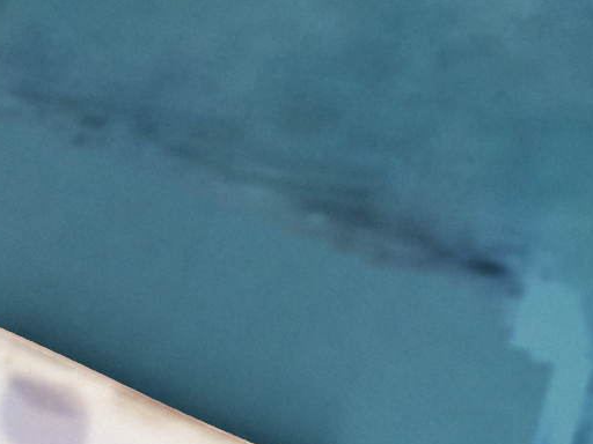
viewer distance to the point at x=368, y=372: 28.4 cm
camera range to the point at x=105, y=93: 31.2 cm
estimated depth of the point at x=36, y=435: 25.3 cm
straight-line distance the point at x=105, y=93 to the point at x=528, y=241: 11.1 cm
the point at x=528, y=241 distance from viewpoint: 29.6 cm
the point at x=352, y=110 depth estimate: 30.9 cm
the point at x=588, y=119 z distance from camera: 30.7 cm
